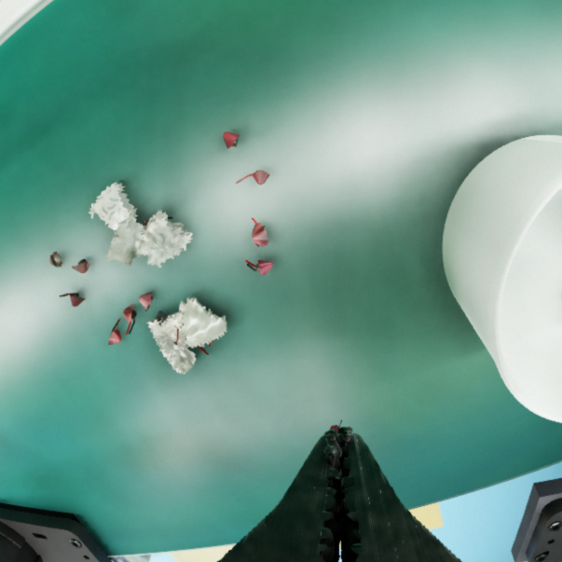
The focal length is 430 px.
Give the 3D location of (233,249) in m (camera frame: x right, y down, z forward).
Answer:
(-0.019, -0.012, 0.167)

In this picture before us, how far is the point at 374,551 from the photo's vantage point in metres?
0.044

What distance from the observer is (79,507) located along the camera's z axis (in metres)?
0.251

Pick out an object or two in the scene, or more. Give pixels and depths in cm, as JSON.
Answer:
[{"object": "white cup", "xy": [525, 199], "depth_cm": 9.0}]

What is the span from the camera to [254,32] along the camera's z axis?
13.5 cm

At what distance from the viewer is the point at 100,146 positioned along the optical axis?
15.6cm

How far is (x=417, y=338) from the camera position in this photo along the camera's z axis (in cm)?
17.2

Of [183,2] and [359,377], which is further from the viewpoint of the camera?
[359,377]

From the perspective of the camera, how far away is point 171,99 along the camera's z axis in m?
0.147

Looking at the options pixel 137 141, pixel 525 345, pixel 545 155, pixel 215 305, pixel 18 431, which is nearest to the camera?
pixel 545 155

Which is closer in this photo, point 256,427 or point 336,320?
point 336,320

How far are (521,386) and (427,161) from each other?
0.084 meters

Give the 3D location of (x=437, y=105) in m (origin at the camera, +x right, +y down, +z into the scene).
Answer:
(0.052, -0.063, 0.136)

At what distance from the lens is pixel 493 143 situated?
138 mm

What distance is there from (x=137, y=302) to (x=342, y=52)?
128 mm

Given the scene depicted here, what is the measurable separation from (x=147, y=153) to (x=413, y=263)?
0.362 ft

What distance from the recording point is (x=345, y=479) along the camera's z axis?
2.53 inches

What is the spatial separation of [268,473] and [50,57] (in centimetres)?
22.4
